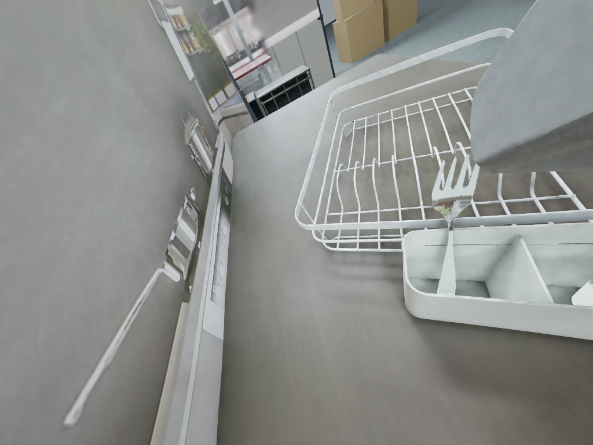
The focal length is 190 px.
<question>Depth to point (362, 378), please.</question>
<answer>About 194 millimetres.</answer>
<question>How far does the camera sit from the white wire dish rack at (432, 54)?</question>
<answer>About 363 millimetres.</answer>
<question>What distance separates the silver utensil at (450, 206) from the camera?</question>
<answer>About 145 millimetres.</answer>
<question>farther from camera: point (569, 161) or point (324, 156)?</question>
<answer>Point (324, 156).</answer>
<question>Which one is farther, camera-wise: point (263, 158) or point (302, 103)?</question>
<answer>Point (302, 103).</answer>
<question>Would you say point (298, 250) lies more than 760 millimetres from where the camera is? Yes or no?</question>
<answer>No.</answer>
